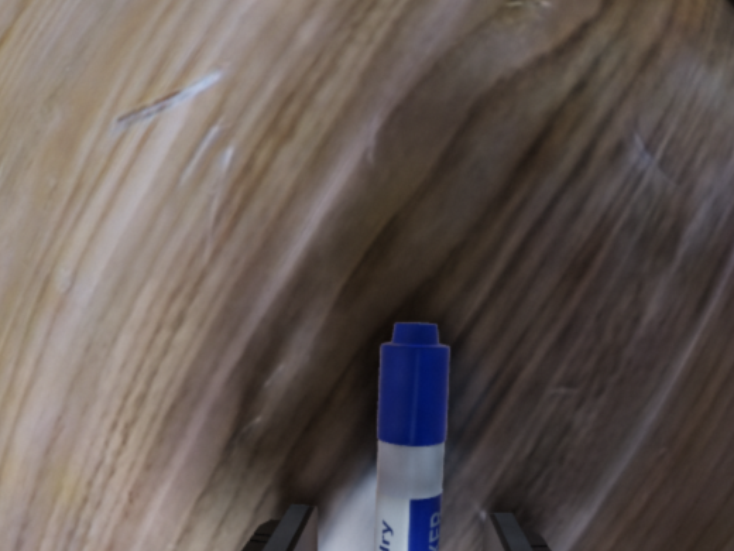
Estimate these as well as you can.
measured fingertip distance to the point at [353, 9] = 15 centimetres
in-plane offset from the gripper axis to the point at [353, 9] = Left by 1 centimetre, then up by 15 centimetres
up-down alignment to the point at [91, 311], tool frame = Up by 6 centimetres
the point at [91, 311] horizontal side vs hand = Left
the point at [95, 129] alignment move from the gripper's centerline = Left by 9 centimetres, then up by 12 centimetres
